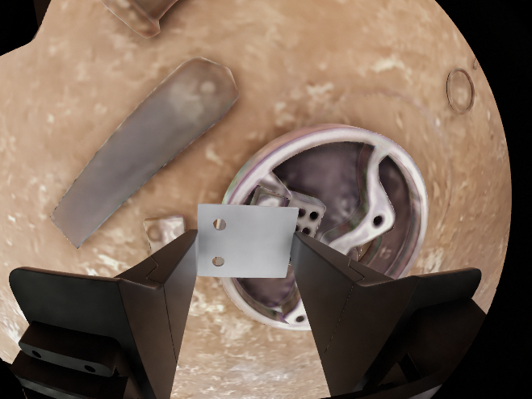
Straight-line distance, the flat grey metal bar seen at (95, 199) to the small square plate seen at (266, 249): 11 cm.
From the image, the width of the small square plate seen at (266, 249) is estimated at 4 cm.
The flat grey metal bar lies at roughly 15 cm from the camera.
